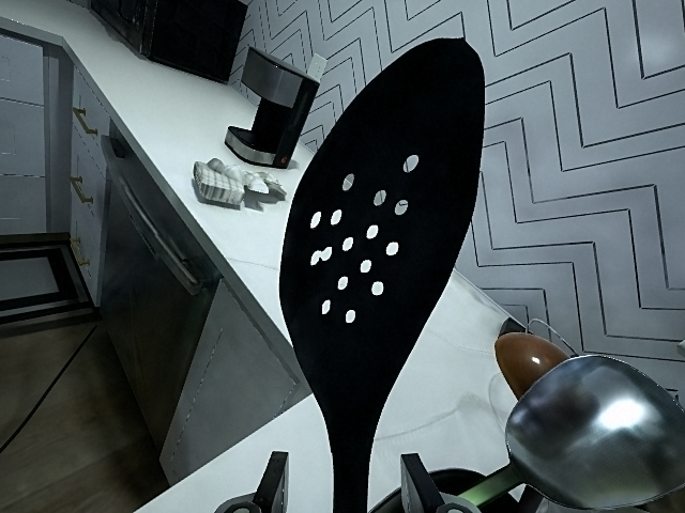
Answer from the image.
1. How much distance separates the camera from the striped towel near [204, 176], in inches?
approximately 23.2 in
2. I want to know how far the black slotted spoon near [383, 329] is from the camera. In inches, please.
approximately 5.1 in
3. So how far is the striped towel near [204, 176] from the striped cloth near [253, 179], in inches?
approximately 3.9 in
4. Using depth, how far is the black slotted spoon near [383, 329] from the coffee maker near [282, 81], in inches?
approximately 30.3 in
